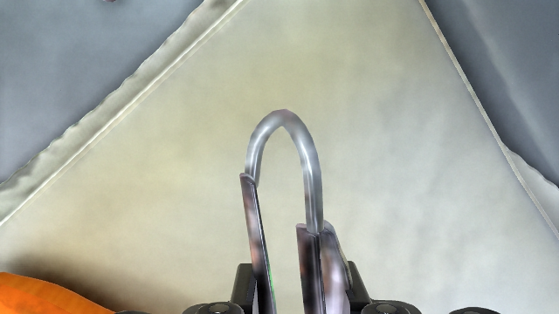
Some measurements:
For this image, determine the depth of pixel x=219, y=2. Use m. The depth is 0.223 m.
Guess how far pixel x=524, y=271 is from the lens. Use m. 0.259 m.
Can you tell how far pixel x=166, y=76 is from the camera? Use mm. About 207 mm.
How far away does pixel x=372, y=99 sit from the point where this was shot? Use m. Estimated at 0.211 m.
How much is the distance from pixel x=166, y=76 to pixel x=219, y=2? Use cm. Best guess: 4.8 cm.
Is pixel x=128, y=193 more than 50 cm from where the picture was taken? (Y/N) N.
